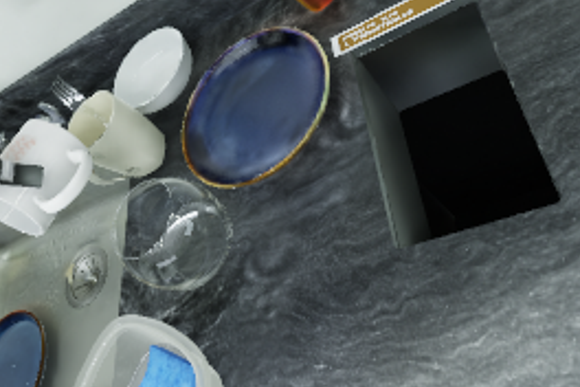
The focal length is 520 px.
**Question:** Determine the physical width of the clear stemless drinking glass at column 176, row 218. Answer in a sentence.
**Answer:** Edge to edge, the clear stemless drinking glass at column 176, row 218 spans about 133 millimeters.

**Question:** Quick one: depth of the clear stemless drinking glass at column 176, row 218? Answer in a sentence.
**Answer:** The clear stemless drinking glass at column 176, row 218 lies at roughly 527 millimeters from the camera.

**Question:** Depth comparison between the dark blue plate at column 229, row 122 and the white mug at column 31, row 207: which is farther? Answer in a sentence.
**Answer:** Of the pair the dark blue plate at column 229, row 122 and the white mug at column 31, row 207, the one farther out is the dark blue plate.

